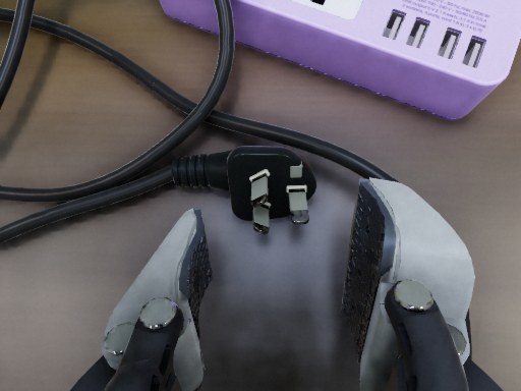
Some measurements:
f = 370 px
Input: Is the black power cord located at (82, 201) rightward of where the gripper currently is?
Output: No
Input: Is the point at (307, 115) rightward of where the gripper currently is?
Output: Yes
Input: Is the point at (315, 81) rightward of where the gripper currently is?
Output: Yes
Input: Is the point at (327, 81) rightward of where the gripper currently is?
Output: Yes
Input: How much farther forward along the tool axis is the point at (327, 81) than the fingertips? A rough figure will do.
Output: 3in
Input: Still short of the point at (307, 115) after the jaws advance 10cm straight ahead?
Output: No
